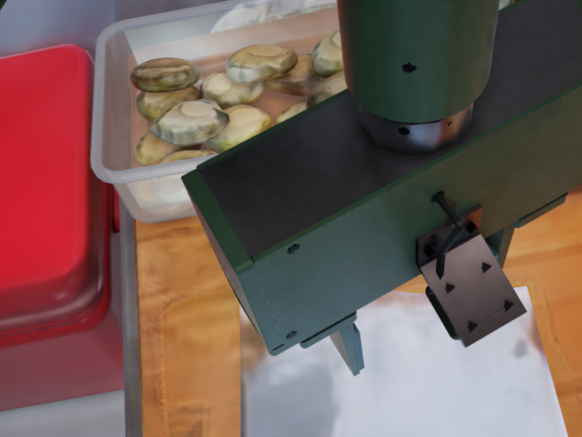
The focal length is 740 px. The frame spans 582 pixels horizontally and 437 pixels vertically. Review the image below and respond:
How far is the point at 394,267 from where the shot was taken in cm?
27.3

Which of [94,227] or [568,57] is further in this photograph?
[94,227]

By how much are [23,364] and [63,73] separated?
0.483m

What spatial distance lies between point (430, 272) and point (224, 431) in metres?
0.249

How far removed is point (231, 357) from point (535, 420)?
0.196 metres

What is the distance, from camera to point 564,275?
1.651 feet

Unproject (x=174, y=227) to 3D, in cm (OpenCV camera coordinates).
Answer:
(-8.9, 0.7, 56.6)

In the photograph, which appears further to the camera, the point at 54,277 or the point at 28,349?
the point at 28,349

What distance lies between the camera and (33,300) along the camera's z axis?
1.013 meters

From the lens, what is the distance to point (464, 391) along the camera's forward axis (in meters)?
0.469

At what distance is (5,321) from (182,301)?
601mm

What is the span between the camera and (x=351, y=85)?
0.718 feet

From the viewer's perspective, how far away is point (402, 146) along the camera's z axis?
231 mm

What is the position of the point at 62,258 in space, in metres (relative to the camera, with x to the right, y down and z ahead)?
(-0.322, 0.057, 1.038)

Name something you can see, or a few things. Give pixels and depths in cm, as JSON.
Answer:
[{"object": "shellfish", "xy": [183, 121], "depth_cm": 56.3}]

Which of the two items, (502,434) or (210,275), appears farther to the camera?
(210,275)

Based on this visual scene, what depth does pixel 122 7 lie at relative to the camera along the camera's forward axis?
2.533 feet

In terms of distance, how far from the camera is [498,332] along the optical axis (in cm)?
48.7
